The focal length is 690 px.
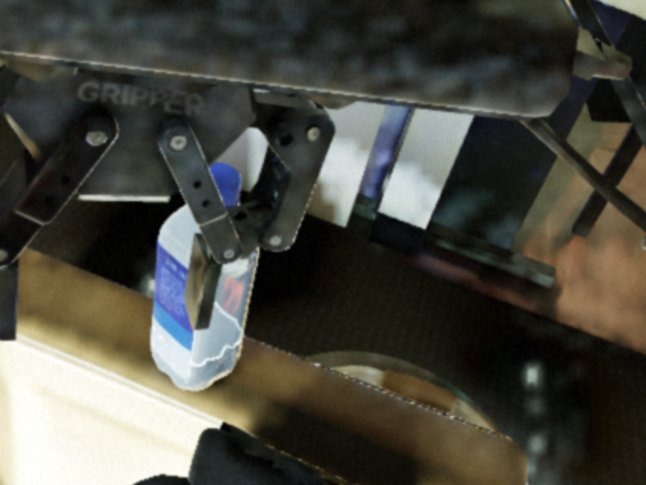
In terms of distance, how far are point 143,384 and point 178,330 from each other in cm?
6.7

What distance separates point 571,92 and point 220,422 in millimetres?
1448

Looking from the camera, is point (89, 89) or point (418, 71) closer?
point (418, 71)

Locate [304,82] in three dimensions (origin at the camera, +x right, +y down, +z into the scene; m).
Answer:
(-0.004, -0.030, 0.130)

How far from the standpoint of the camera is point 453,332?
5.564 ft

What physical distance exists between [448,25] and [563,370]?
1.678 meters

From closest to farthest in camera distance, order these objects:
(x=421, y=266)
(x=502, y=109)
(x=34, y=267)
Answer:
(x=502, y=109) < (x=34, y=267) < (x=421, y=266)

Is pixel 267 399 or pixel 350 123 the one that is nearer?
pixel 267 399

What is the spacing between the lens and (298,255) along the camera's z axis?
1.787m

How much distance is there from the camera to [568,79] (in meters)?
0.150

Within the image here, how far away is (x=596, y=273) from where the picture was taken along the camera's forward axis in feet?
6.645

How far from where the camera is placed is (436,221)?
2000mm

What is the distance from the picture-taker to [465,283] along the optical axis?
1.853m

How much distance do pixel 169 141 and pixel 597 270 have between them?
200.9cm

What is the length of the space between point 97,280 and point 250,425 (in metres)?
0.197

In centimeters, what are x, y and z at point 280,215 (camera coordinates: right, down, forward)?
(-1.6, -1.0, 26.1)

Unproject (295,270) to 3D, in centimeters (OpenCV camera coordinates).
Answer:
(-7.0, 7.2, 173.8)

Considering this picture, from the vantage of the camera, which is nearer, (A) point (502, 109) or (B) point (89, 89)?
(A) point (502, 109)

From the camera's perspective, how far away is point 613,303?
1934 mm

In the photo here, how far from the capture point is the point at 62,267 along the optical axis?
23.71 inches

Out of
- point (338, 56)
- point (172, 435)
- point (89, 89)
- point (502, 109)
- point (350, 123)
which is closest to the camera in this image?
point (338, 56)

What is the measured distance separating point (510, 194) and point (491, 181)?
0.196 feet

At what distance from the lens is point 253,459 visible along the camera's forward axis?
0.341m
